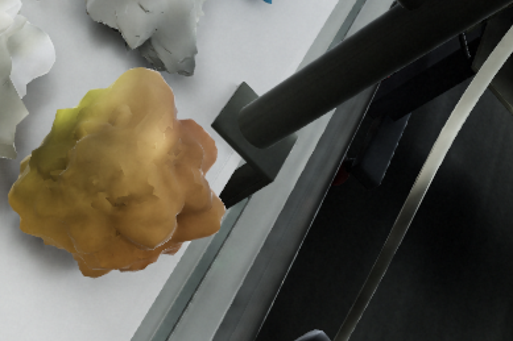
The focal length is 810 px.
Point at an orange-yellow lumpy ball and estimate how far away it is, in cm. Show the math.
Position in the image: (119, 179)
Edge pixels: (22, 231), (208, 132)
Span in the image = sqrt((208 - 22)^2 + (231 - 132)^2) = 211 px
Actual span: about 7.9 cm
Depth = focal length * actual span / span in the image = 810 * 7.9 / 211 = 30.3 cm
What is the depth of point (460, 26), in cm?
33.0
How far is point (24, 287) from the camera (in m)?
0.312
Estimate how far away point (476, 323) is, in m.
1.772
